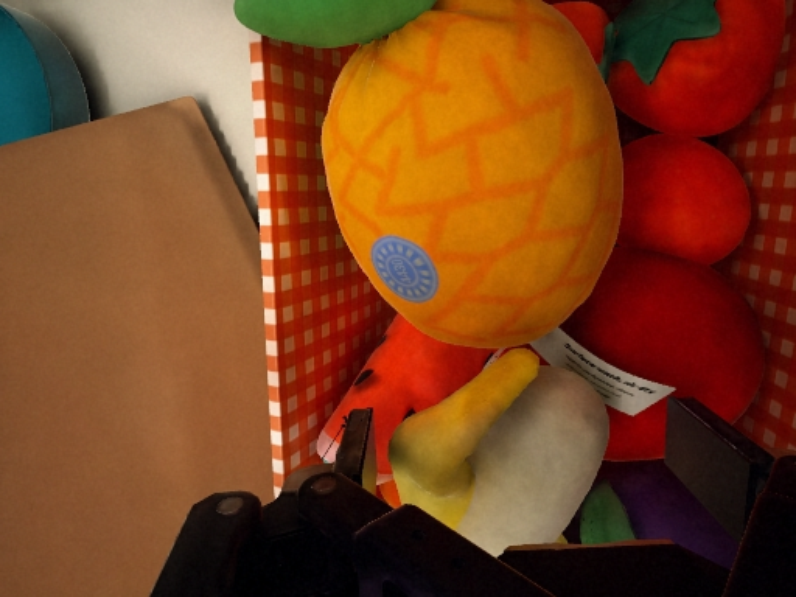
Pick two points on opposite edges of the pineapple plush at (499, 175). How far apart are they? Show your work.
Physical span ≈ 7.5 cm
Opposite edges: (349, 249), (615, 119)
Span in the image = √((615 − 349)² + (249 − 119)²) = 296 px
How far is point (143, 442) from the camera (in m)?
0.237
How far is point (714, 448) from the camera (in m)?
0.128
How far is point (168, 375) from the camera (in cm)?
24.4
